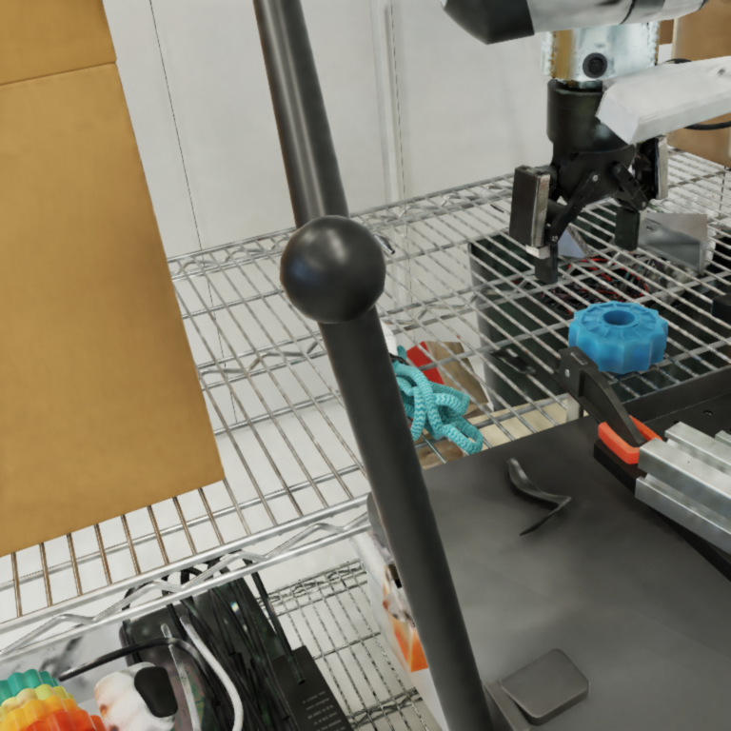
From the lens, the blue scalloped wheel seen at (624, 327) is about 0.74 m away.
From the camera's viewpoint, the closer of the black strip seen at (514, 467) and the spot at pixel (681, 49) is the black strip seen at (514, 467).
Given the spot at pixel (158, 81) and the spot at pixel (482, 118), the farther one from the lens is the spot at pixel (482, 118).
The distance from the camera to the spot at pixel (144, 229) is 0.55 m.
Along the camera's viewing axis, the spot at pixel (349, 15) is 1.66 m out.
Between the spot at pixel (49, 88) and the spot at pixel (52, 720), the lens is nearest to the spot at pixel (49, 88).
